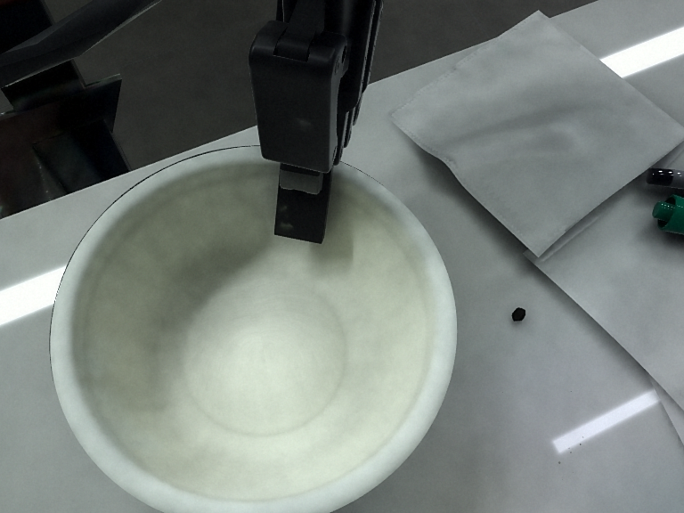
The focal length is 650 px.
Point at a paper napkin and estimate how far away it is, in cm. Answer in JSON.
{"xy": [532, 166], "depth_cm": 34.8}
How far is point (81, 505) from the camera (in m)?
0.282
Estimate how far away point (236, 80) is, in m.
1.426
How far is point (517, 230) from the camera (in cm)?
33.2
